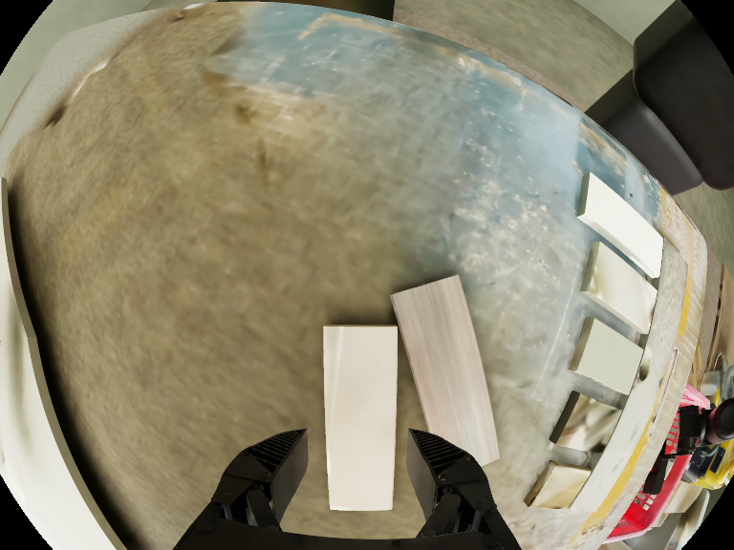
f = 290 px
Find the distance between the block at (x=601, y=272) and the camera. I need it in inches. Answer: 7.3 inches, roughly.
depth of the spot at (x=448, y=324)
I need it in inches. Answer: The spot at (x=448, y=324) sits about 7.1 inches away.
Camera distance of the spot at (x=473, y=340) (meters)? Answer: Its depth is about 0.179 meters.
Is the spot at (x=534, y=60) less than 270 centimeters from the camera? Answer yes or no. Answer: Yes
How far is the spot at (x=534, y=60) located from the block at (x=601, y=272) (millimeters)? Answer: About 1708 millimeters apart.
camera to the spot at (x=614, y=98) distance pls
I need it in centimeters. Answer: Estimated at 25.9 centimeters.
